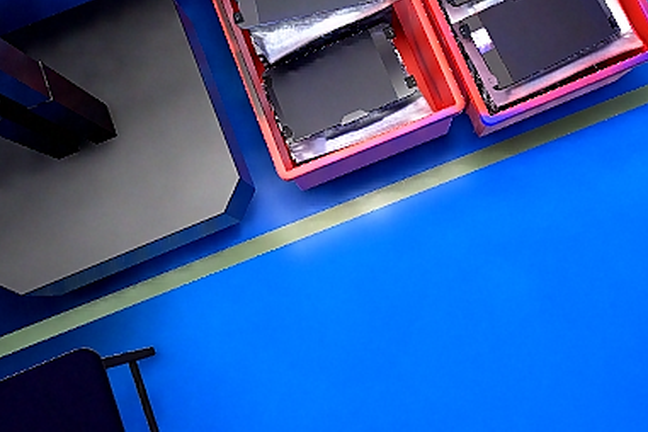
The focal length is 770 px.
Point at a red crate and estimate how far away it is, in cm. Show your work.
Location: (441, 92)
Endpoints: (240, 71), (419, 0)
Size in pixels = sqrt((419 - 240)**2 + (71 - 0)**2) = 193 px
True size ~ 43.8 cm
Distance from the camera = focal length * true size / size in pixels = 770 * 43.8 / 193 = 174.7 cm
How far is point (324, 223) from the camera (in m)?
1.970
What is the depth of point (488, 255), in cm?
194.4
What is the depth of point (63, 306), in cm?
194.0
